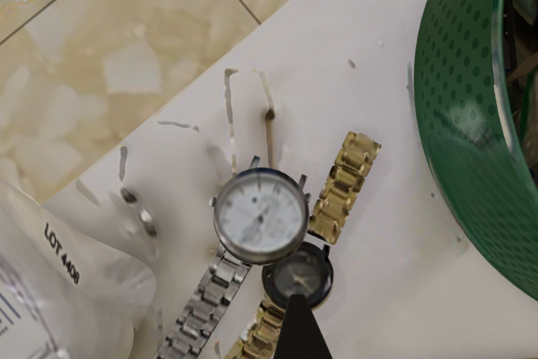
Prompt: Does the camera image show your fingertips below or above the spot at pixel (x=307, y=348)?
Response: above

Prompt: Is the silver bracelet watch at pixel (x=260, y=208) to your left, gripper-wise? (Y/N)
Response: Y

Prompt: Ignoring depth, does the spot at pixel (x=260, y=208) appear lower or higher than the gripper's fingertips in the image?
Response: higher

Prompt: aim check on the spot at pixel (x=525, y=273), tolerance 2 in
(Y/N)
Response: N

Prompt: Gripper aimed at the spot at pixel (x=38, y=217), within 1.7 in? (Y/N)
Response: N

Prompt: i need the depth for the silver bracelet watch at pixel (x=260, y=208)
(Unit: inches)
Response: approximately 5.4 in

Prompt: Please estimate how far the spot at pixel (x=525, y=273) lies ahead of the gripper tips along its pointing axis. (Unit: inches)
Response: approximately 0.7 in

